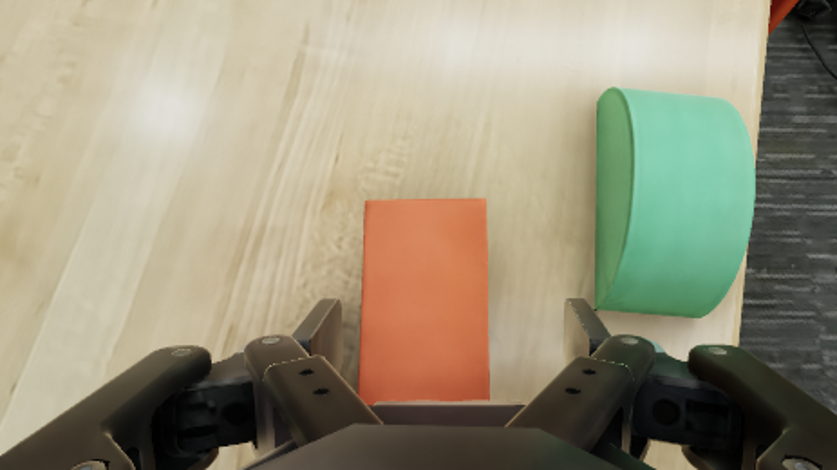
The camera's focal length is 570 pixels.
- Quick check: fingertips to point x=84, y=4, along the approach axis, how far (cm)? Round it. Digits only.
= 6
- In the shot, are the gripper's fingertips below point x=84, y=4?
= yes
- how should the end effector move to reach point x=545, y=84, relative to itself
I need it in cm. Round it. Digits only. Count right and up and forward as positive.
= (4, 8, 5)
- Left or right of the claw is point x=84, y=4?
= left
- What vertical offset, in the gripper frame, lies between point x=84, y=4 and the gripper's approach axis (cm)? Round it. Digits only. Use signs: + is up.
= 11
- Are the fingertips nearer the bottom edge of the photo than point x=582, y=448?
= no
